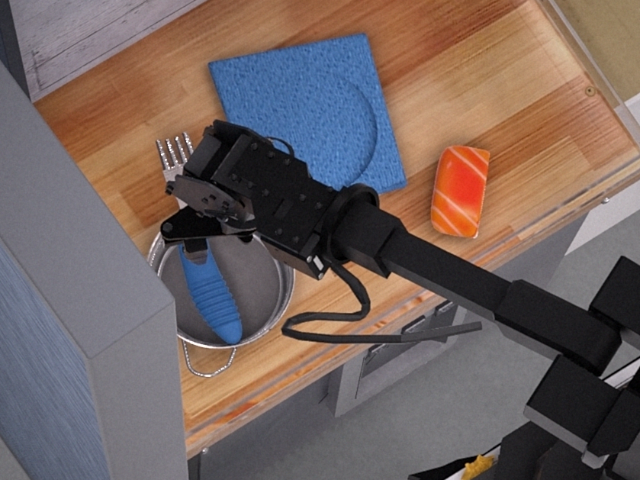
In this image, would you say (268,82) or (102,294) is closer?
(102,294)

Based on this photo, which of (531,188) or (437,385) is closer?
(531,188)

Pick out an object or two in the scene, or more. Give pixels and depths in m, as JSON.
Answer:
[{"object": "fork", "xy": [213, 307], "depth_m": 1.955}]

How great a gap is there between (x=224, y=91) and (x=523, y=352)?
617 millimetres

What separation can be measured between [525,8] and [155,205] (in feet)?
0.96

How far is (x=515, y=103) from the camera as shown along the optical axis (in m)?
2.04

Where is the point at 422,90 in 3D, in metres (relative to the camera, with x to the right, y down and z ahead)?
(0.070, -0.103, 2.037)

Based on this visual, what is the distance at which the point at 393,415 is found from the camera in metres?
2.54

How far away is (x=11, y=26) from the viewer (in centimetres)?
170.8

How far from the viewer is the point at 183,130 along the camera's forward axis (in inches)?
79.70

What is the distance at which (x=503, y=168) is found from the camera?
2.02 m

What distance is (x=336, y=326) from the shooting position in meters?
1.99

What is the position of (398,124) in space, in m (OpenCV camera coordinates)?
(0.054, -0.080, 2.030)

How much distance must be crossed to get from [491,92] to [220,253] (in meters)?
0.22

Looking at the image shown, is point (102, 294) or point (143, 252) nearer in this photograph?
point (102, 294)

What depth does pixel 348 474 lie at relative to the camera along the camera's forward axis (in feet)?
8.29

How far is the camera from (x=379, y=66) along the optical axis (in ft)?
6.69

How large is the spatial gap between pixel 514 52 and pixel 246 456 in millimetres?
470
